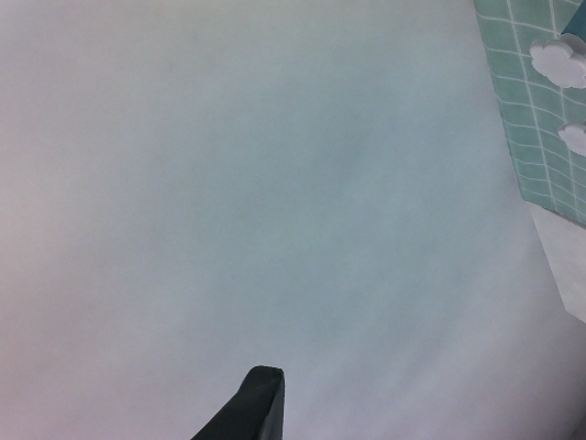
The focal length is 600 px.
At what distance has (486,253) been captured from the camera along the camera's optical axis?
937 millimetres

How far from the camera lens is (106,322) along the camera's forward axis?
43.5cm

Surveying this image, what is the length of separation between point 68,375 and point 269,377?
375 mm

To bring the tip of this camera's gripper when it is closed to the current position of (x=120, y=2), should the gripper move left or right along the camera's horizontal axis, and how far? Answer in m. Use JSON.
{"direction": "left", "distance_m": 0.141}

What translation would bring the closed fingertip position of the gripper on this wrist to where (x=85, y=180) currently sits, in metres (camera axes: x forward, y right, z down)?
(0.252, -0.174, -0.060)

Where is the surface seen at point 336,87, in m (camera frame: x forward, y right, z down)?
(0.479, 0.035, -0.106)

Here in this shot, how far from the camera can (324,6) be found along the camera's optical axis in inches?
16.72

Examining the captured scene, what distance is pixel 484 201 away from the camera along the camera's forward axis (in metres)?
0.820

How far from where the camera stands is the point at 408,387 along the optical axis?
1.006 metres

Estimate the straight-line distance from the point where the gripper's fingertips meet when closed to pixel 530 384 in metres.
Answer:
1.941

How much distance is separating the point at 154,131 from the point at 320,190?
0.195 meters

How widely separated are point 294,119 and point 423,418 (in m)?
0.890

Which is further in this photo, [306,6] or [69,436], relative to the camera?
[69,436]

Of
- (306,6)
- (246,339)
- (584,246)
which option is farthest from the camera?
(584,246)

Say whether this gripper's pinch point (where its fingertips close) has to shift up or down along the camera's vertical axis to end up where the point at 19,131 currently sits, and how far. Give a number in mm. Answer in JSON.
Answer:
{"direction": "up", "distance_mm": 83}

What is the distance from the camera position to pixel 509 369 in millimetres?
1514

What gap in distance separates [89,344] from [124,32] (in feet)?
0.735

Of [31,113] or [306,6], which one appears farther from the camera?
[306,6]

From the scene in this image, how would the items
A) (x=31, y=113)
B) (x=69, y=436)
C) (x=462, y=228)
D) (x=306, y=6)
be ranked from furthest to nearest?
(x=462, y=228) > (x=69, y=436) > (x=306, y=6) > (x=31, y=113)

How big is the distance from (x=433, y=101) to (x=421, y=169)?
3.29 inches

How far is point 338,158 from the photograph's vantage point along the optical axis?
0.530 m

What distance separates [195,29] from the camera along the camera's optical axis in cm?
36.1

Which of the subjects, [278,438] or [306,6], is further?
[306,6]

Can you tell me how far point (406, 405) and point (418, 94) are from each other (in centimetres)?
66.0

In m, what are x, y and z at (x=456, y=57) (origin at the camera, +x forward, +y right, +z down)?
(0.581, 0.159, -0.158)

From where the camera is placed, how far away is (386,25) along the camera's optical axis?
483mm

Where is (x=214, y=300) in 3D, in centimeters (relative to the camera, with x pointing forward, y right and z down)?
(51.1, -6.6, 6.8)
